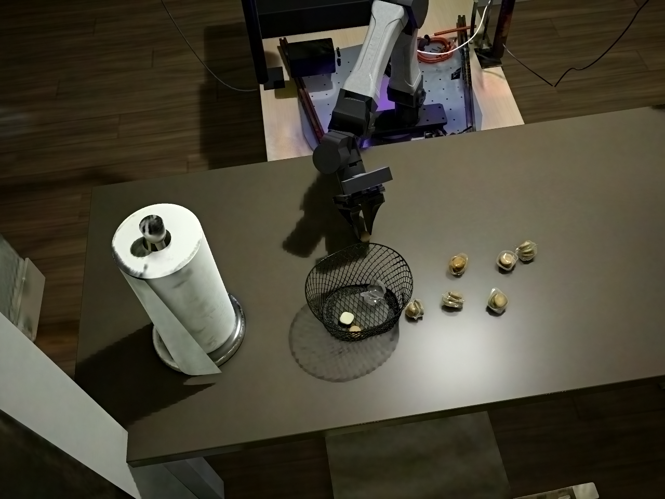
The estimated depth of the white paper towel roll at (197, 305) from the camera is 1.0 m.
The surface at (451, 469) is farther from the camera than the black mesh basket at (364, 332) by 0.2 m.
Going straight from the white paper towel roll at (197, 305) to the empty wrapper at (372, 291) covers 0.4 m.
